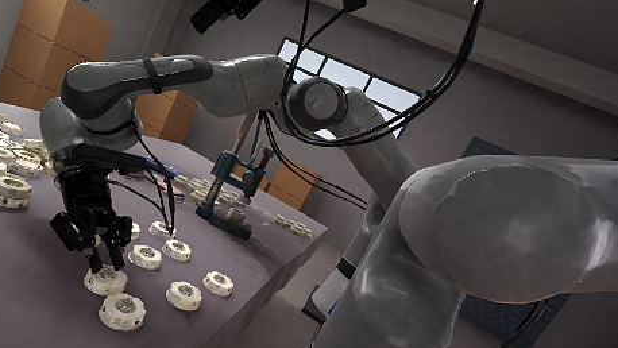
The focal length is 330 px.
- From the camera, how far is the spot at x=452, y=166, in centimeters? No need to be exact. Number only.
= 27
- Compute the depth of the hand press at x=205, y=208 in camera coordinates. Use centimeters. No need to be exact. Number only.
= 104
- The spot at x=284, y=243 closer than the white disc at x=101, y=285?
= no
